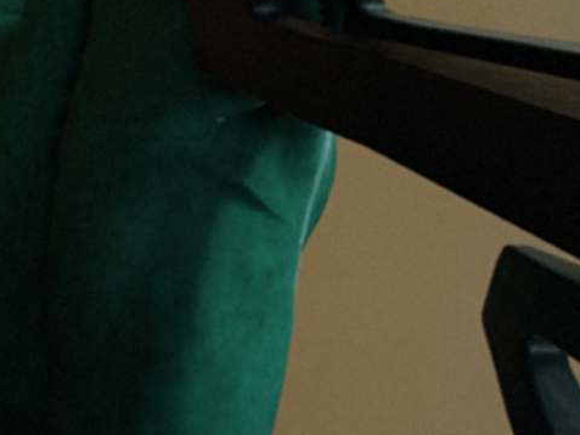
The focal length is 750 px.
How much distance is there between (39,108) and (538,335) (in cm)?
8.7

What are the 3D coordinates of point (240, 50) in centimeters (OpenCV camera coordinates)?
(-0.6, -2.1, 9.4)

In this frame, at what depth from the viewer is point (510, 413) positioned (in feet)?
0.388

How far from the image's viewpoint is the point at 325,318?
0.436 meters

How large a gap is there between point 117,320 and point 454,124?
6.0 cm

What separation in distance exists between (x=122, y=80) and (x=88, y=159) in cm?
1.3

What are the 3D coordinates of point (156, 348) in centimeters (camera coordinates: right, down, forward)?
(-1.9, 1.9, 10.7)

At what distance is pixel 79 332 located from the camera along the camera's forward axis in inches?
4.21

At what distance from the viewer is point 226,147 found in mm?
115

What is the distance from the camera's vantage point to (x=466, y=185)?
2.66 inches

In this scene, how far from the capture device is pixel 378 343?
0.436 metres

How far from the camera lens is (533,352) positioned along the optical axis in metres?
0.114

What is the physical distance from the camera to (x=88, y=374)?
0.105 m

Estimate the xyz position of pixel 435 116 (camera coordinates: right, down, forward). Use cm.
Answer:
(1.3, -0.9, 6.9)

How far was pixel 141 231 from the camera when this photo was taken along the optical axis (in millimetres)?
109
